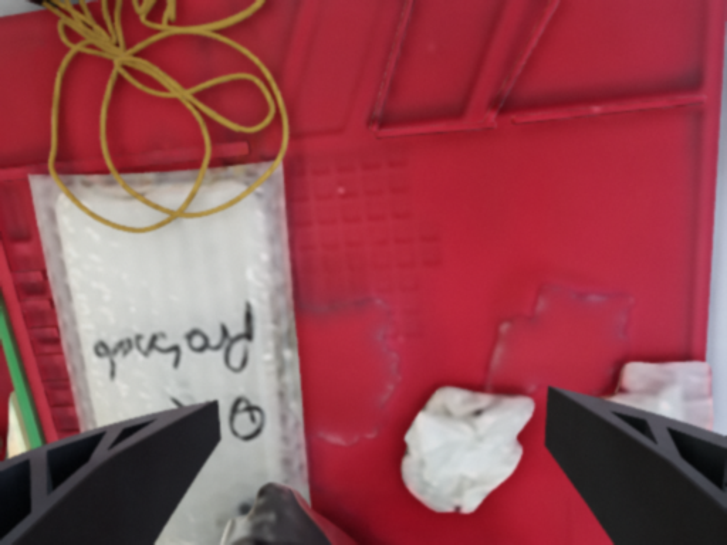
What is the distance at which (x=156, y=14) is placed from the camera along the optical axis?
0.162 metres

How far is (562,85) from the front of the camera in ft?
0.495

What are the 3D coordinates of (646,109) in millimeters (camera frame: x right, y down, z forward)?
(86, -49, 148)

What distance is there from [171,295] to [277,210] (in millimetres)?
50

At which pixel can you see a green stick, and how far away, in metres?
(34, 419), 0.208 metres

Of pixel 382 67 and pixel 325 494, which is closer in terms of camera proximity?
pixel 382 67

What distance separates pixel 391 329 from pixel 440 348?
19 millimetres

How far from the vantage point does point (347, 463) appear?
19.5cm

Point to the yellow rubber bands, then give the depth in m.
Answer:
[115,56], 0.165 m

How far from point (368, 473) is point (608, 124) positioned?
0.153m

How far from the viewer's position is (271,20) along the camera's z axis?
15.8 centimetres

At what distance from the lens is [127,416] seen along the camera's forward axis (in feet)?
0.629

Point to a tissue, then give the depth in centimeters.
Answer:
(483,426), 17.2 centimeters

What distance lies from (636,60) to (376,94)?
7.9cm

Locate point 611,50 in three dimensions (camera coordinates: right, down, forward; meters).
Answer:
(0.074, -0.067, 0.147)

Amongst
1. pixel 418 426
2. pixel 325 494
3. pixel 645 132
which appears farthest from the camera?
pixel 325 494

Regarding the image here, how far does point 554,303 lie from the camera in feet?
0.551

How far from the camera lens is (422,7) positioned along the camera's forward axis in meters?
0.151

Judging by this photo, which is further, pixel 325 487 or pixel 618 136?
pixel 325 487

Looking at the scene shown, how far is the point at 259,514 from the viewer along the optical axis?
6.21 inches
